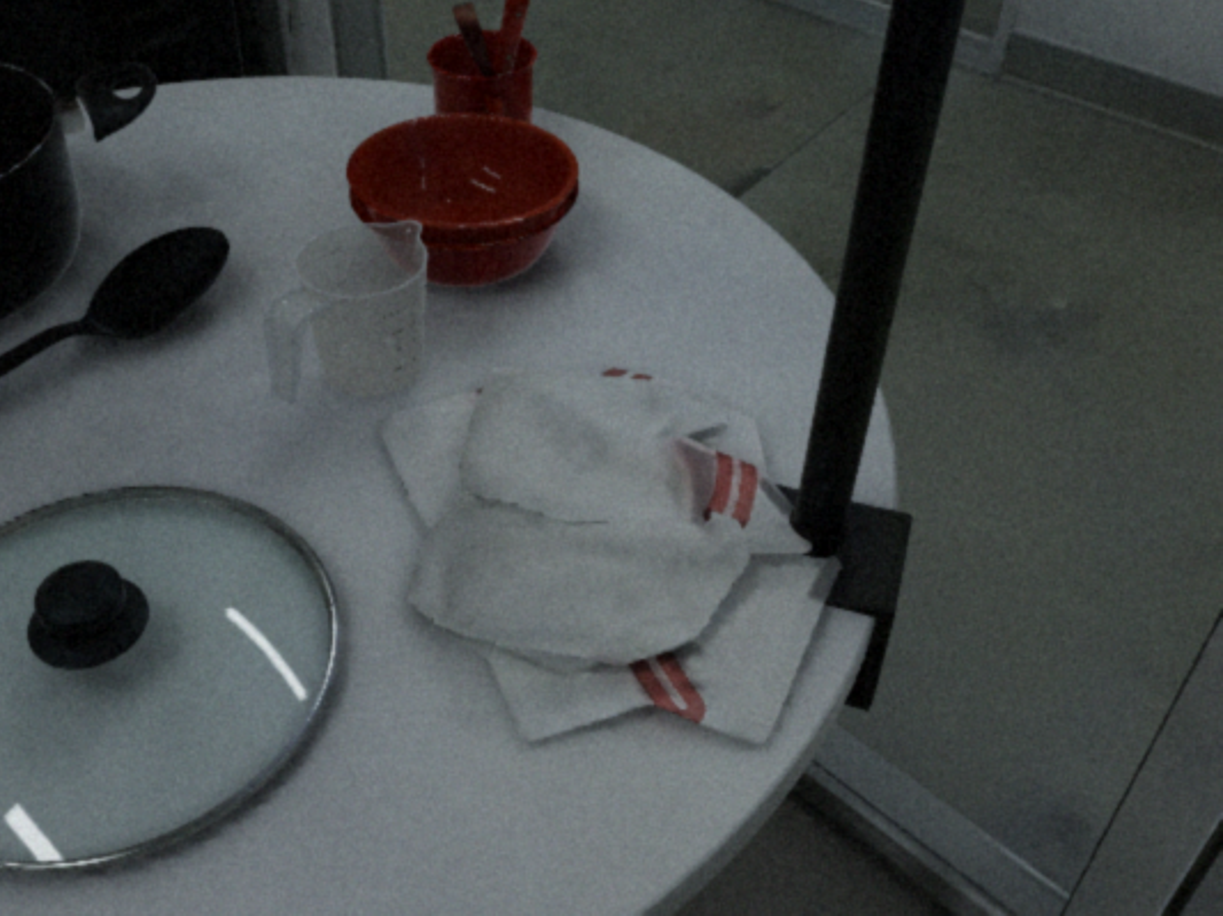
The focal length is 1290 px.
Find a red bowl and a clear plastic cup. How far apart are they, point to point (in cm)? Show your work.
Red bowl: pixel (505, 180), depth ≈ 96.4 cm
Clear plastic cup: pixel (384, 320), depth ≈ 77.7 cm
Gap across the image ≈ 14.6 cm
Depth gap = 96.4 − 77.7 = 18.7 cm
Distance = √(gap across the image² + depth gap²) = √(14.6² + 18.7²) = 23.7 cm
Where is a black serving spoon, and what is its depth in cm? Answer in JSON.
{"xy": [138, 301], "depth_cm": 90.0}
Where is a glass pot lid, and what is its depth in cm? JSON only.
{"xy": [134, 692], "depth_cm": 61.9}
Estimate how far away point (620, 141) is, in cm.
106.7
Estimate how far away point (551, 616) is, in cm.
64.0
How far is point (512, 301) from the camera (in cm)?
90.2
